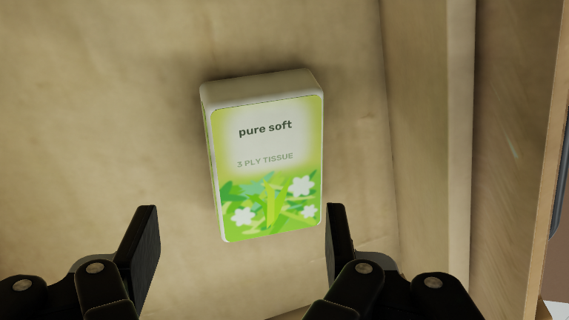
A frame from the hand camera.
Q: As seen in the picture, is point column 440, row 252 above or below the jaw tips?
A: below
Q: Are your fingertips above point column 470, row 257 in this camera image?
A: yes
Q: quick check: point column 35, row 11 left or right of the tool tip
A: left
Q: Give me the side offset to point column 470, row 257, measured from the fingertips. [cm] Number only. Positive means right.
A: +10.4
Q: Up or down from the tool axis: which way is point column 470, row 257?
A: down
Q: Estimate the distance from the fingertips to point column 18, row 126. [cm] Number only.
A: 10.7
